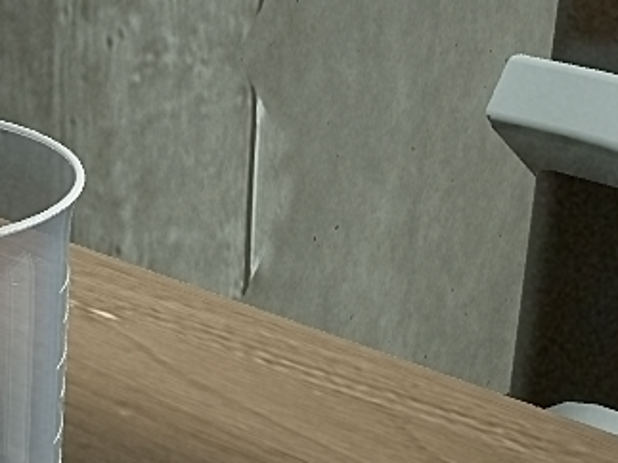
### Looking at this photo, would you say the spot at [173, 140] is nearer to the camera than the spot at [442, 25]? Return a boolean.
true

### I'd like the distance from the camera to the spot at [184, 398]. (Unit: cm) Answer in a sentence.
The distance between the lens and the spot at [184, 398] is 48.2 centimetres.

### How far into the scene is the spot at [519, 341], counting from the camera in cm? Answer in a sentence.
Measured from the camera, the spot at [519, 341] is 77.6 centimetres away.

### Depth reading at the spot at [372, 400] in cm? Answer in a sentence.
The distance between the lens and the spot at [372, 400] is 48.9 centimetres.

